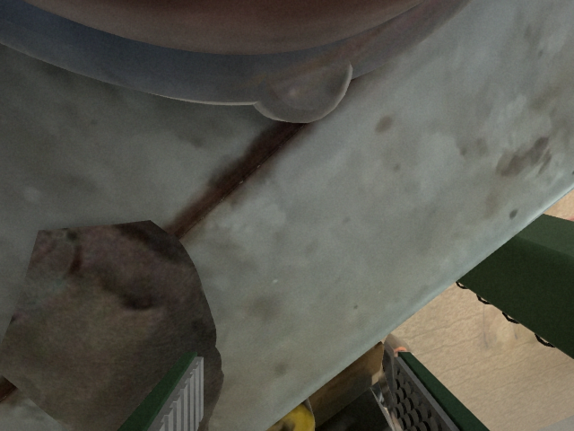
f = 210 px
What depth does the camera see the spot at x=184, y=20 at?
3.6 centimetres
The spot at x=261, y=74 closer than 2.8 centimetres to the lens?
no
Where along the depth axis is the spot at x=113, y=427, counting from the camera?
14.7 centimetres
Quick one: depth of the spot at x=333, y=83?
6.7 centimetres
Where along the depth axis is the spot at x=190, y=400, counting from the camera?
6.9 centimetres
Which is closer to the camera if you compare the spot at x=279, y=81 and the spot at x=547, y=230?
the spot at x=279, y=81
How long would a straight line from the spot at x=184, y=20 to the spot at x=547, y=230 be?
54.0 centimetres
